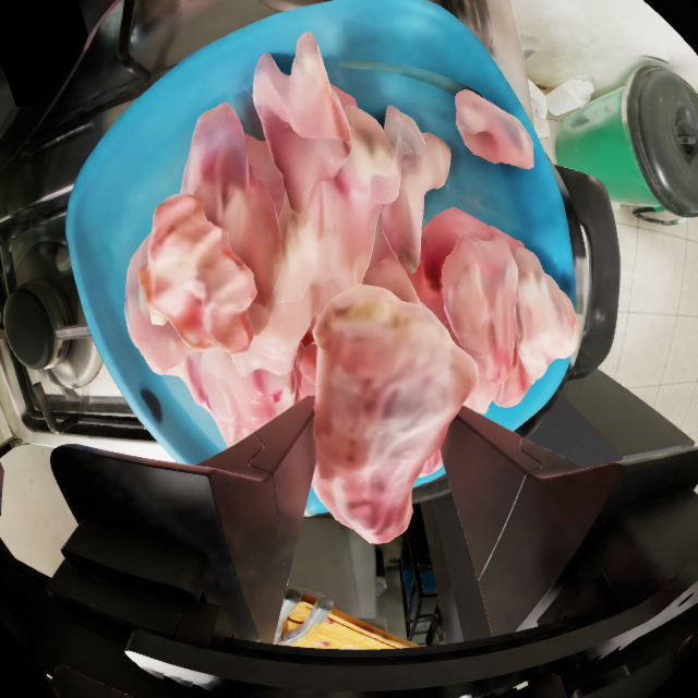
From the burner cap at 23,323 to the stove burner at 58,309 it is 1.3 in.
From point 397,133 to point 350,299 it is 3.5 in.
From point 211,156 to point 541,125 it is 9.7 in.
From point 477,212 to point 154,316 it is 5.6 in.
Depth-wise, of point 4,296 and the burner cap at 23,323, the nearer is the burner cap at 23,323.
